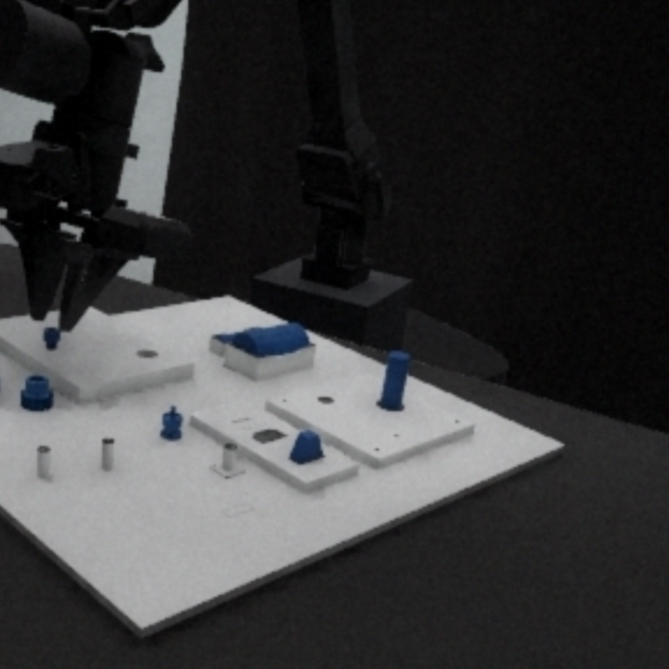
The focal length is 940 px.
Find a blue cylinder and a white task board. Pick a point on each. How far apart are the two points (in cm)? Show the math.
Blue cylinder: pixel (391, 382), depth ≈ 69.0 cm
White task board: pixel (242, 495), depth ≈ 57.3 cm
Offset in the image plane ≈ 12.9 cm
Depth offset = 69.0 - 57.3 = 11.7 cm
Total distance = √(offset in the image plane² + depth offset²) = √(12.9² + 11.7²) = 17.4 cm
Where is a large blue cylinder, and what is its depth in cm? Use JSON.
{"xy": [265, 340], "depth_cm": 74.6}
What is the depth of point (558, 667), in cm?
46.6
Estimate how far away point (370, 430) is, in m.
0.660
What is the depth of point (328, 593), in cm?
50.3
